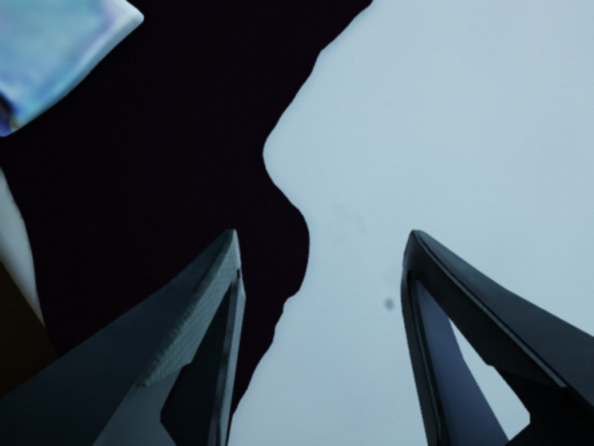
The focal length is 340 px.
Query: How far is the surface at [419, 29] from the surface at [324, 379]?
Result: Around 24.8 cm.
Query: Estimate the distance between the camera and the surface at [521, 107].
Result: Around 22.2 cm.
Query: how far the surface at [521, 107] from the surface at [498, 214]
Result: Around 7.1 cm.
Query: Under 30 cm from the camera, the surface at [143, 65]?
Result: Yes.
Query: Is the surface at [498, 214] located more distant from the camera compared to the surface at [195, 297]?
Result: Yes.
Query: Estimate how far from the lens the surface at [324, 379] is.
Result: Around 24.6 cm.
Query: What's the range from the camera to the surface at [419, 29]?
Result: Around 22.1 cm.
